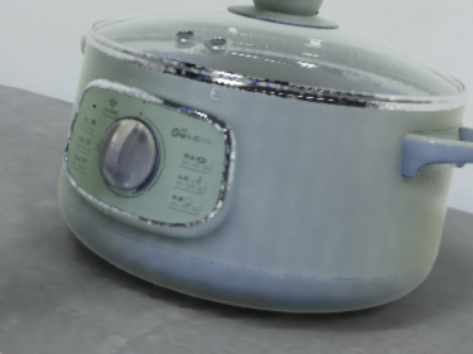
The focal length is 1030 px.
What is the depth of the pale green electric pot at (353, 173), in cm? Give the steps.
True size: about 22.8 cm
Edge pixels: (64, 152), (444, 217)
Size in the image = sqrt((444 - 64)^2 + (217 - 152)^2) = 386 px
Distance = focal length * true size / size in the image = 1030 * 22.8 / 386 = 60.8 cm
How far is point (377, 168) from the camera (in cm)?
56.2
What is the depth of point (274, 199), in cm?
55.6
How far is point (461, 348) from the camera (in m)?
0.606
